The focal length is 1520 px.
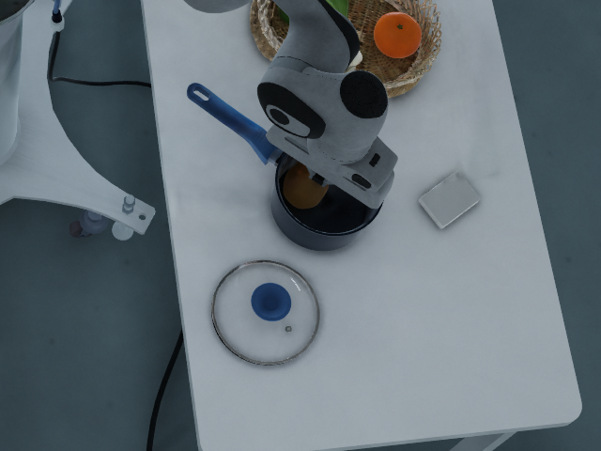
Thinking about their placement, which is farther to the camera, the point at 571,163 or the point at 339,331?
the point at 571,163

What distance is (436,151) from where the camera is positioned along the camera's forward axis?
246.7 centimetres

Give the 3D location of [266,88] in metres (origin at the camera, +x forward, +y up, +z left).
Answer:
(2.080, 0.188, 0.047)

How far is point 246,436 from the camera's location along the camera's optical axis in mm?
2228

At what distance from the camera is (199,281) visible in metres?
2.31

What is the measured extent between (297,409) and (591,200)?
1316mm

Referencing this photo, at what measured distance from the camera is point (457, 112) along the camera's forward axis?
98.54 inches

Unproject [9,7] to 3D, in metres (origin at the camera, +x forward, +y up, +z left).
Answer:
(2.422, 0.349, 0.465)

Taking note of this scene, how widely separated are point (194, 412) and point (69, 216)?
3.177 feet

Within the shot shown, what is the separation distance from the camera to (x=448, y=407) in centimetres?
230.7

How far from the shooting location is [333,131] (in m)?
2.08

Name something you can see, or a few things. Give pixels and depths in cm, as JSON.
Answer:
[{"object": "orange fruit", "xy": [397, 41], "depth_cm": 245.3}, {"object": "glass lid", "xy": [270, 327], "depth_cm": 227.4}]

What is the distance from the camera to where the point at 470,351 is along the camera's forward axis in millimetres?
2348

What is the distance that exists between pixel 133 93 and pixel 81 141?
16.1 cm

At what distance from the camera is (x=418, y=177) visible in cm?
244.4

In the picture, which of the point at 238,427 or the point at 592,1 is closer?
the point at 238,427

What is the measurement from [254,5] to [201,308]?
0.53m

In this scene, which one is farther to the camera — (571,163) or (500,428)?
(571,163)
